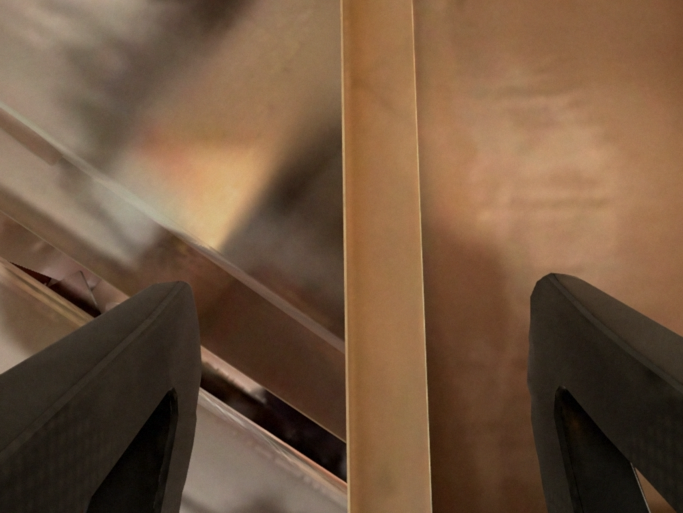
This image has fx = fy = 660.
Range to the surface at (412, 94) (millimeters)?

120 millimetres

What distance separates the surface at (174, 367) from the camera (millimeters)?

76 millimetres

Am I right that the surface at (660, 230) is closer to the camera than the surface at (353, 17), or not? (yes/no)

no

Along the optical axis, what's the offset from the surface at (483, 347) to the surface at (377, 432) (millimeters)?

-41 millimetres

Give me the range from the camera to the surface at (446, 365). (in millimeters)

149 millimetres

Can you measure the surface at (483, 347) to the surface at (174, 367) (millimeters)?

90 millimetres

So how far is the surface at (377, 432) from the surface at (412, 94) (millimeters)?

60 millimetres

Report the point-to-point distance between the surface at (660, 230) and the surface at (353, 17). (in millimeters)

88 millimetres

